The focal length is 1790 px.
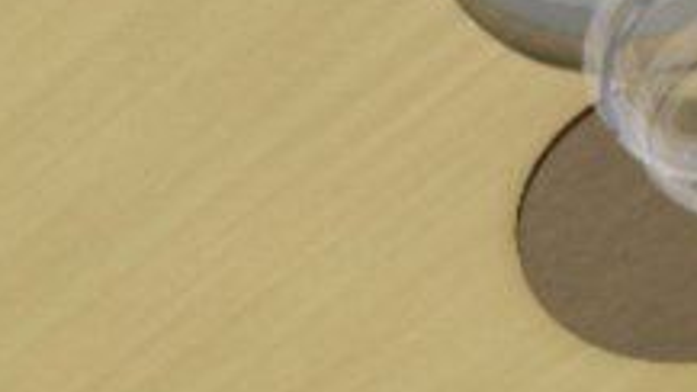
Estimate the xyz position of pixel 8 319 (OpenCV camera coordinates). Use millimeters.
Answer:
(-95, 35, 496)

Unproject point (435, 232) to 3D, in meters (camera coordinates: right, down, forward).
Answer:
(0.023, 0.010, 0.486)

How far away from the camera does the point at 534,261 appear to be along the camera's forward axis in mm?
489

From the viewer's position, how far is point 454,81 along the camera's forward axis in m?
0.455

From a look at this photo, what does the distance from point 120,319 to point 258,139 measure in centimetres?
7.3

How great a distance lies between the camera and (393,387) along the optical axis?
1.707ft

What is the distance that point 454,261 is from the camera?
492 millimetres

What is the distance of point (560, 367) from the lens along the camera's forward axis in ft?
1.703

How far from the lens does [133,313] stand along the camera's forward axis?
497 mm

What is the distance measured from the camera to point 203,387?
51.6 cm

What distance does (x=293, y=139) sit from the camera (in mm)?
464

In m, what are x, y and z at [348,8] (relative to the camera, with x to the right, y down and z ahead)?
(0.000, -0.046, 0.440)

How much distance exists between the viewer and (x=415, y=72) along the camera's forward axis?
45.3 cm
